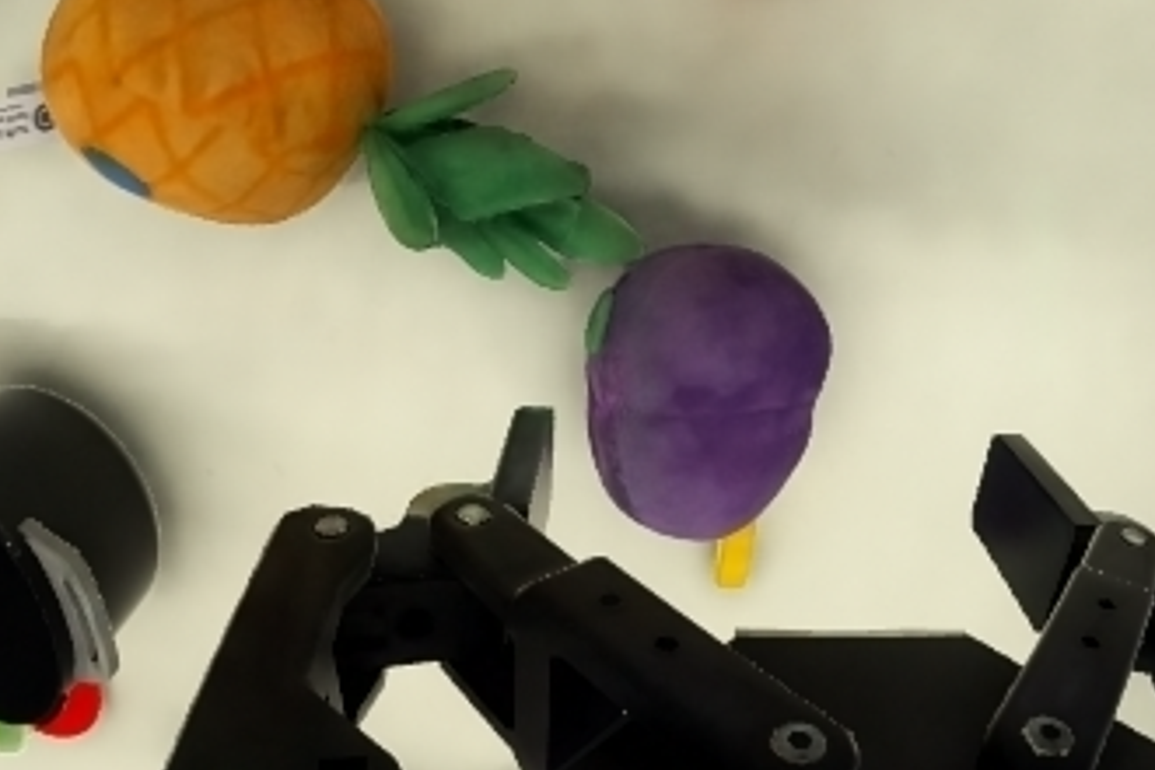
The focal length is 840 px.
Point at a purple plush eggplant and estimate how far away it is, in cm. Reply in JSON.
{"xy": [736, 393], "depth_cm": 21.2}
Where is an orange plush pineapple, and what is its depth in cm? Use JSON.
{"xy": [148, 43], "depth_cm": 16.2}
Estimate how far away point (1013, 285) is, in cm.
26.0
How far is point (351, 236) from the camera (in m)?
0.263
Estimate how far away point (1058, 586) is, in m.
0.121
